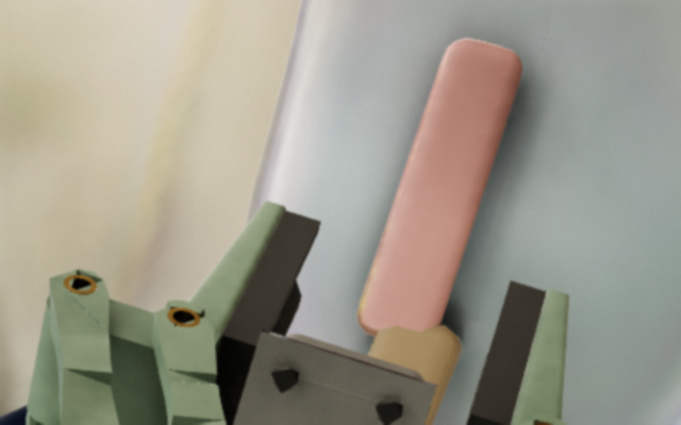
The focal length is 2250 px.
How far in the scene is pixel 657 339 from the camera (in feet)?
1.641

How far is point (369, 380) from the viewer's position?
1.081ft

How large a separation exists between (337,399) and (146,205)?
28.6 cm

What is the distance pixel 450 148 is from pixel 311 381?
6.98 inches

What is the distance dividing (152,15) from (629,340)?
188 millimetres

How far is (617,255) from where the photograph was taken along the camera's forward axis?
50.4cm

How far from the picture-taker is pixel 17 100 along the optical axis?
617 mm

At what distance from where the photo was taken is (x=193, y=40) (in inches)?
24.41

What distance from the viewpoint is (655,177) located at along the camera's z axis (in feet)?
1.667

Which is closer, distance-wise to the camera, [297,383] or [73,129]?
[297,383]

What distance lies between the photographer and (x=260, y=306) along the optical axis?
1.373 ft

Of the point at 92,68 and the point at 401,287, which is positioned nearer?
the point at 401,287

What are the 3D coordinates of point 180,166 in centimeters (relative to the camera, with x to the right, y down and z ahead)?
(-4.4, -1.3, 61.2)

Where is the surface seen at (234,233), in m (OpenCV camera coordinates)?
(-0.029, 0.006, 0.607)

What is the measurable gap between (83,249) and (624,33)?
0.171m

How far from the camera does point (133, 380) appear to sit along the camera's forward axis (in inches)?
15.80

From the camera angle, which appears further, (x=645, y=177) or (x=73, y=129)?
(x=73, y=129)

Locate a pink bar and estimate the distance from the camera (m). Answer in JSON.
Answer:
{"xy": [476, 81], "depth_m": 0.504}
